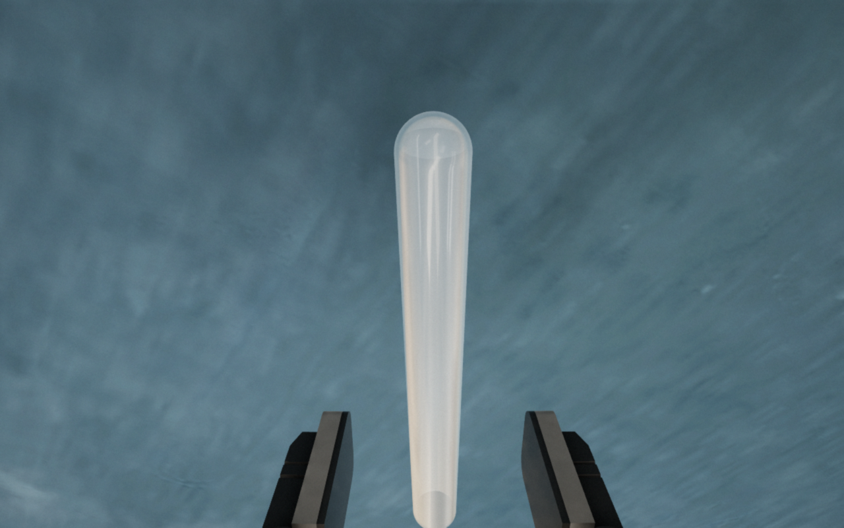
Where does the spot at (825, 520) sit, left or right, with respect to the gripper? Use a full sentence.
To grasp the spot at (825, 520), the jaws have to slide right.
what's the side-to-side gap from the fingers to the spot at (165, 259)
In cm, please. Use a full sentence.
Taken left-right from the claw, the spot at (165, 259) is located 9.1 centimeters left.
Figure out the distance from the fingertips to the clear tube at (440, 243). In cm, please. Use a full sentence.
The gap from the gripper tips to the clear tube at (440, 243) is around 5.5 centimeters.
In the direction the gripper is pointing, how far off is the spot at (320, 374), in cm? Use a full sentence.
Along the gripper's pointing direction, the spot at (320, 374) lies ahead of the fingertips by 6.9 centimeters.
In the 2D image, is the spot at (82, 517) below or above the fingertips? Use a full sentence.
The spot at (82, 517) appears below the fingertips in the 2D image.
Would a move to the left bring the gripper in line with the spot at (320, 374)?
Yes
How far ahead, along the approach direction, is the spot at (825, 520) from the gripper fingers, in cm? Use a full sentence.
Counting only the direction the gripper points, the spot at (825, 520) is ahead of the jaw tips by 10.0 centimeters.
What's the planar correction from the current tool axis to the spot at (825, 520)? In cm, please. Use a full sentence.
The in-plane displacement from the gripper axis to the spot at (825, 520) amounts to 21.6 centimeters right and 14.4 centimeters down.
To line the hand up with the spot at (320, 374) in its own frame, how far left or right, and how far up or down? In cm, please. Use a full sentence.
Aligning the claw with the spot at (320, 374) in gripper coordinates takes 4.5 centimeters left and 2.6 centimeters down.
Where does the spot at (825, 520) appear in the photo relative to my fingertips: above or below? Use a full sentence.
In the photo, the spot at (825, 520) is below the fingertips.
